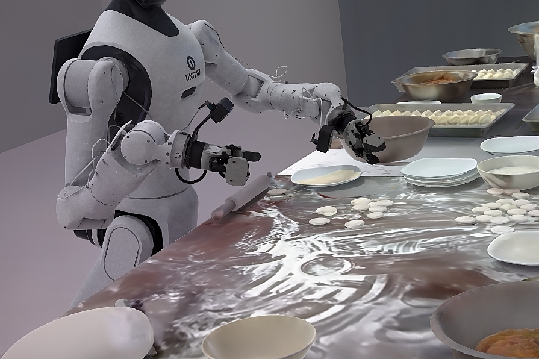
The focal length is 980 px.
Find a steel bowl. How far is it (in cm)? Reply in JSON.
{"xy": [448, 84], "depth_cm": 344.1}
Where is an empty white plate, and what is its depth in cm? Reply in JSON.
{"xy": [536, 141], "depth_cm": 274.6}
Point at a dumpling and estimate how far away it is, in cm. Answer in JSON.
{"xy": [476, 118], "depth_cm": 306.8}
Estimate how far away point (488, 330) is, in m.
1.52
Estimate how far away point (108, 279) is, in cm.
256.8
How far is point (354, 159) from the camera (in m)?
2.76
